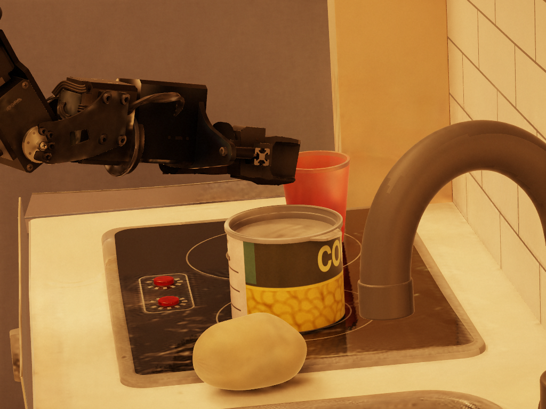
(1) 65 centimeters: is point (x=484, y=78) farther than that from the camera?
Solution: Yes
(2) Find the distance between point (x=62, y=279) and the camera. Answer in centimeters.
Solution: The depth is 129 centimeters.
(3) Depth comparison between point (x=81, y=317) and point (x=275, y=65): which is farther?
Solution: Point (x=275, y=65).
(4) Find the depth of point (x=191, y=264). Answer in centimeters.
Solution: The camera is 129 centimeters from point (x=191, y=264).
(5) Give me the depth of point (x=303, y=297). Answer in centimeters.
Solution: Close to 116 centimeters.
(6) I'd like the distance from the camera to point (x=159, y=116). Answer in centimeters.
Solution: It's roughly 121 centimeters from the lens.
